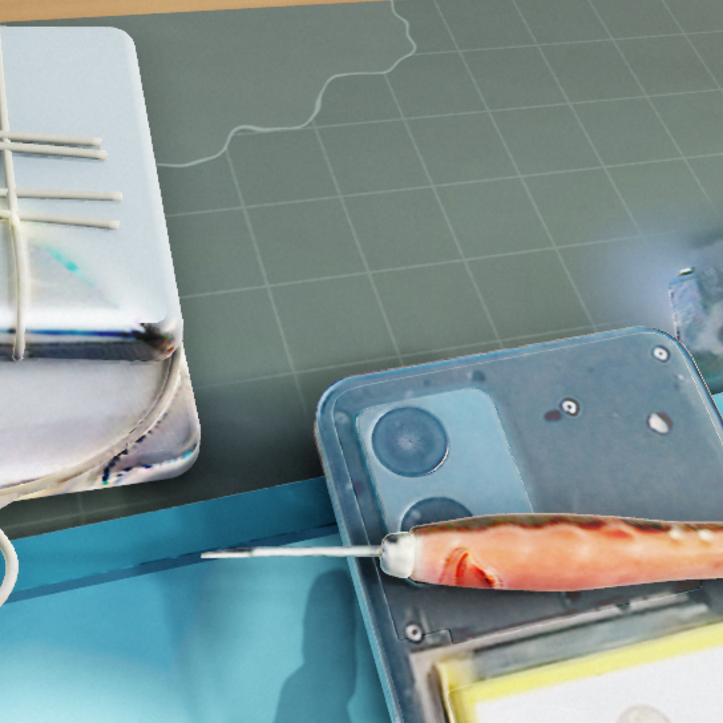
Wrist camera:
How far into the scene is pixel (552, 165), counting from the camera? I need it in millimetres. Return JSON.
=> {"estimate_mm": 291}
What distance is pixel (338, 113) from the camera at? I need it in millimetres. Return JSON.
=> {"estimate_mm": 290}
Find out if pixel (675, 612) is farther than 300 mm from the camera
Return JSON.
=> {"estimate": false}
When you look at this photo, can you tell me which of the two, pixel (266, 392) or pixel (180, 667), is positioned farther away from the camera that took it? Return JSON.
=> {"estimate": "pixel (266, 392)"}
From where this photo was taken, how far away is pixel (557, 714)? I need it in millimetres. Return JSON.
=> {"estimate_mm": 179}
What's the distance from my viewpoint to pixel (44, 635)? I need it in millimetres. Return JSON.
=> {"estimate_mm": 200}
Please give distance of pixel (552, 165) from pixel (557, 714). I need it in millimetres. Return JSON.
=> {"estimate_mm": 156}
